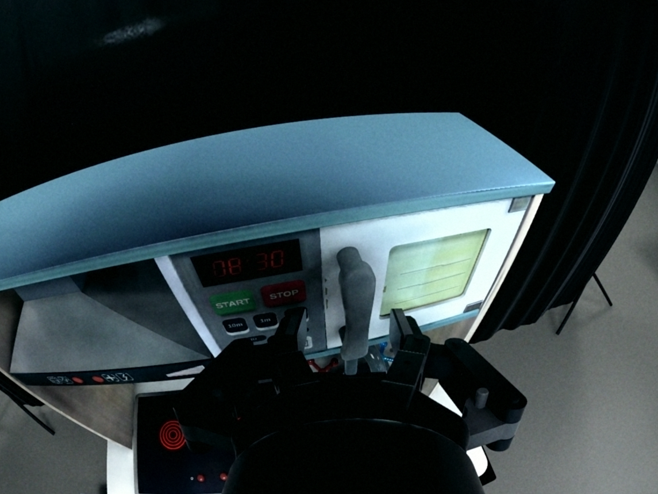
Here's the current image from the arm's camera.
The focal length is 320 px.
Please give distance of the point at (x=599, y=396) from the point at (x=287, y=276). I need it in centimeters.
174.8 cm
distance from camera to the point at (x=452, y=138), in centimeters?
21.7 cm
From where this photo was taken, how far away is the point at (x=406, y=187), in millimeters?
167 mm
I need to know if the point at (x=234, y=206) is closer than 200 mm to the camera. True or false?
true
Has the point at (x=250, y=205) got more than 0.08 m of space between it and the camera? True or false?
true
